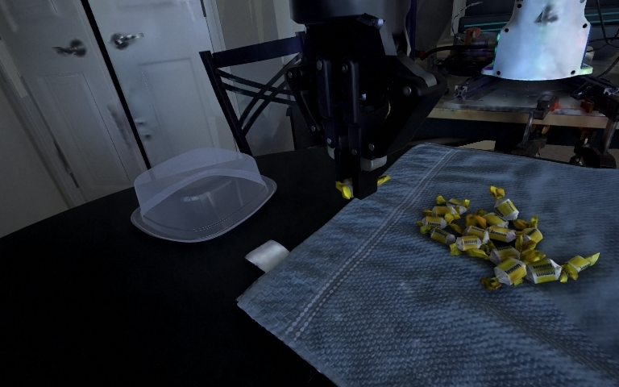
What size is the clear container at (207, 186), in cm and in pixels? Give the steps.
True span ≈ 18.1 cm
Edge pixels: (135, 226), (257, 165)
Span in the image = sqrt((257 - 135)^2 + (226 - 165)^2) = 136 px
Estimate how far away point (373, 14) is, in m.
0.176
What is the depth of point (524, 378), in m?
0.209
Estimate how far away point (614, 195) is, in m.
0.364
